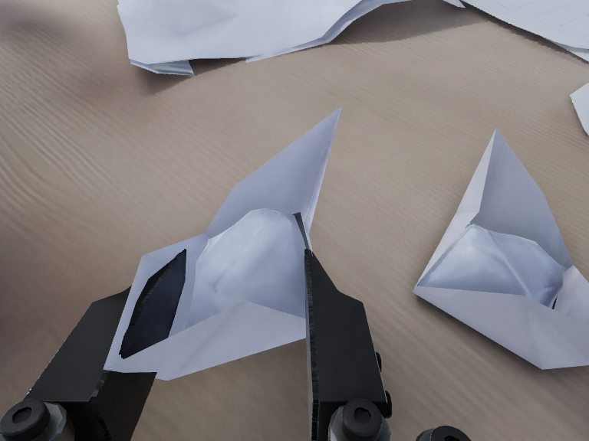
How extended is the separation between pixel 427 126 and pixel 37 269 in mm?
231

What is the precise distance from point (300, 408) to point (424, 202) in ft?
0.396

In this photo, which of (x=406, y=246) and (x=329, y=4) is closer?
(x=406, y=246)

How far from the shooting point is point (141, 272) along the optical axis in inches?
3.66

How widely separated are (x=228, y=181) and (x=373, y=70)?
5.86 inches

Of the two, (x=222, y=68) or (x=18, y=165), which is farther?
(x=222, y=68)

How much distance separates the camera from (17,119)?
0.773 feet

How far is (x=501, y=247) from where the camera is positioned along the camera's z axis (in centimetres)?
15.2

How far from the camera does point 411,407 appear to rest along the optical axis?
0.136 meters

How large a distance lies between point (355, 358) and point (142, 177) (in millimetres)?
174

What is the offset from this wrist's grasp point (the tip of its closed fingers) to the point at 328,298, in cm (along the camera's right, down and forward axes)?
(2.4, 0.7, -3.3)

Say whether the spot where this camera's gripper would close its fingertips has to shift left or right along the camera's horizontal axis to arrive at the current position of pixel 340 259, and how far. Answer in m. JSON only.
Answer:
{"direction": "right", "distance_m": 0.038}

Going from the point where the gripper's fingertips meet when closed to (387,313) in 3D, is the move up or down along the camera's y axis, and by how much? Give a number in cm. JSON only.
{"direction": "down", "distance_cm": 2.9}

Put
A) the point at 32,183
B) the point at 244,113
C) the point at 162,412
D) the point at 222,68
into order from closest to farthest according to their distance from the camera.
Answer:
the point at 162,412 → the point at 32,183 → the point at 244,113 → the point at 222,68

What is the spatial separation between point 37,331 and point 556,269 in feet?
0.729

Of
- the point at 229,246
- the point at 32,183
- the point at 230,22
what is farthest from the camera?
the point at 230,22

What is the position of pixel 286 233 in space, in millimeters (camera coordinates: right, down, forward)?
(-2, 4, 108)

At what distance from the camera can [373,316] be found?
157 mm

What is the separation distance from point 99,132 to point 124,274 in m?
0.110

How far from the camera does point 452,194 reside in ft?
0.652

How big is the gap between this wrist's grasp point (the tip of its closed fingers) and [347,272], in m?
0.065

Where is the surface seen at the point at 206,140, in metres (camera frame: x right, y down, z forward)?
(-0.054, -0.050, 0.224)

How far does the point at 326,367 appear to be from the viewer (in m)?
0.070

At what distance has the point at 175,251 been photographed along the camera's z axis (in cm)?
11.2

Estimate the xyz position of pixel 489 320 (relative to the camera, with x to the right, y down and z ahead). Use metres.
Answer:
(0.078, 0.040, 0.145)

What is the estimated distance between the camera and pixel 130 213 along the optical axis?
7.49 inches

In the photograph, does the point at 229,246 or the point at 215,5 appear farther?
the point at 215,5
